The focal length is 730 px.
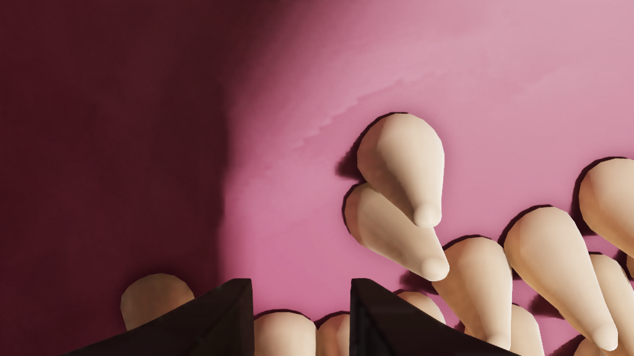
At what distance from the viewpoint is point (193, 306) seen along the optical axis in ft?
0.261

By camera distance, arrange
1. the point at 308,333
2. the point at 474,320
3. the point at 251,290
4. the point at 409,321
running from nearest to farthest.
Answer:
the point at 409,321, the point at 251,290, the point at 474,320, the point at 308,333

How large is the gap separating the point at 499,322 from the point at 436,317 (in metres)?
0.025

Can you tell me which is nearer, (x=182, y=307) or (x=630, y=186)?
(x=182, y=307)

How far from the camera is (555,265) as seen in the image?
0.158 metres

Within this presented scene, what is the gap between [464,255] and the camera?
0.553ft

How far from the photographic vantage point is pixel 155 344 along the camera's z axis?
6.2 cm

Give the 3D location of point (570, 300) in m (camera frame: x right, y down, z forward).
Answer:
(0.052, 0.025, 0.151)

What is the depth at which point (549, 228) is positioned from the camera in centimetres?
16.4

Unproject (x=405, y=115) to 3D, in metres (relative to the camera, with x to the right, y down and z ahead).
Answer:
(0.020, -0.014, 0.162)

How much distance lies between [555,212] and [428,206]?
0.049 meters

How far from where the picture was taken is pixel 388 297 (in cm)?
8.5

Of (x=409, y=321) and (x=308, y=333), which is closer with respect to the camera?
(x=409, y=321)

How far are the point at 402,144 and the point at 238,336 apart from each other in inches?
3.01

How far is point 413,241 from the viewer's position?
144 millimetres

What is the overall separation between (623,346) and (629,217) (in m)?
0.027

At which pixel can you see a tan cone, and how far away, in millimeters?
(569, 272), 155 millimeters

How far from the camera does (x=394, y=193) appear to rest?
0.475ft
